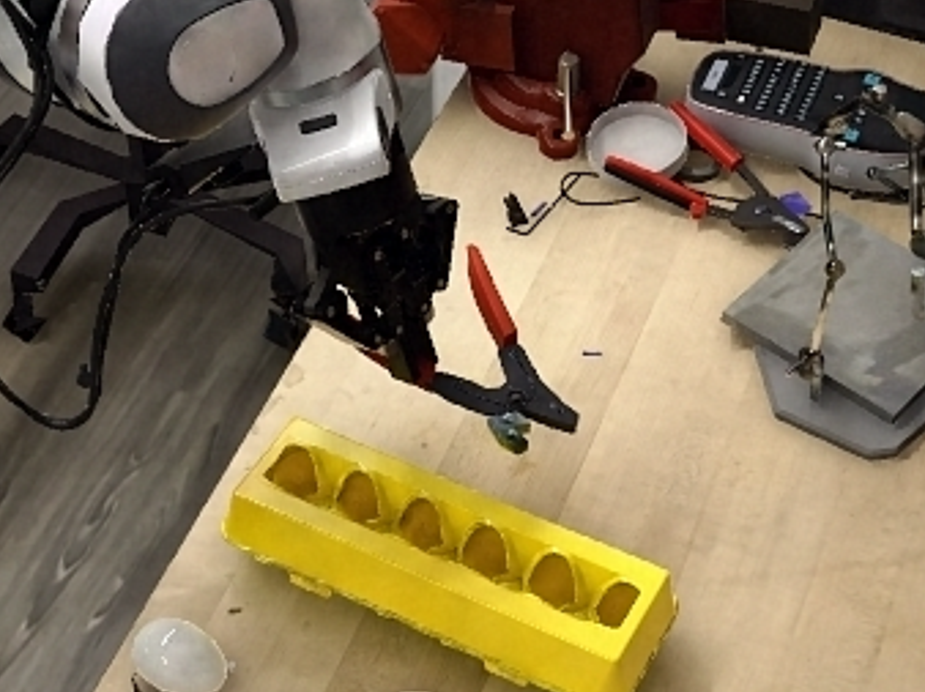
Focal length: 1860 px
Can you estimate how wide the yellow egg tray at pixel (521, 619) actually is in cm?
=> About 9.8 centimeters, judging by the image.
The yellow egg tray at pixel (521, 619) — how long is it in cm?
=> Roughly 28.7 centimeters.
